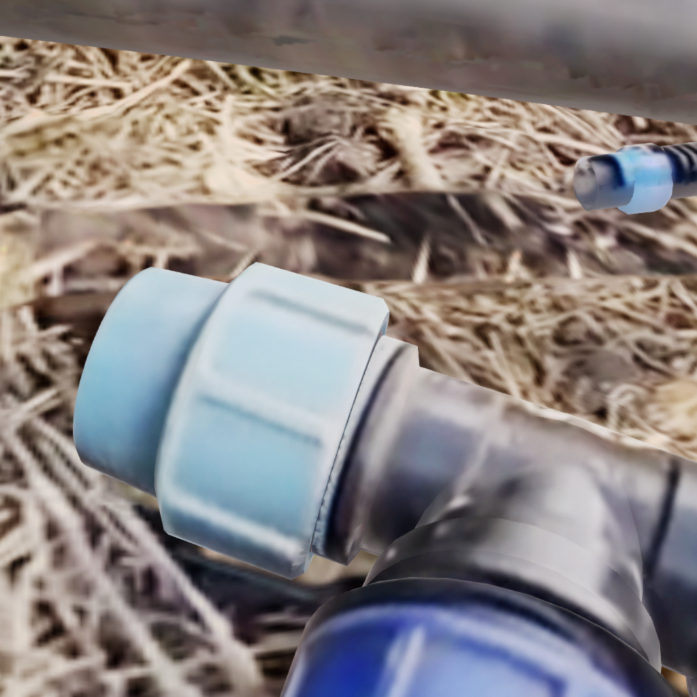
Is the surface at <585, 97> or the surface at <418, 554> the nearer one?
surface at <418, 554>

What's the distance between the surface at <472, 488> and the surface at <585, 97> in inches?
3.3

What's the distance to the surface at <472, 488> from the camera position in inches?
6.6

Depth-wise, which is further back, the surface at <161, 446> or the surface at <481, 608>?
surface at <161, 446>

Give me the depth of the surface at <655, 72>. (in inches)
7.7

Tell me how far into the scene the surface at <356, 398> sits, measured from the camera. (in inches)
6.9

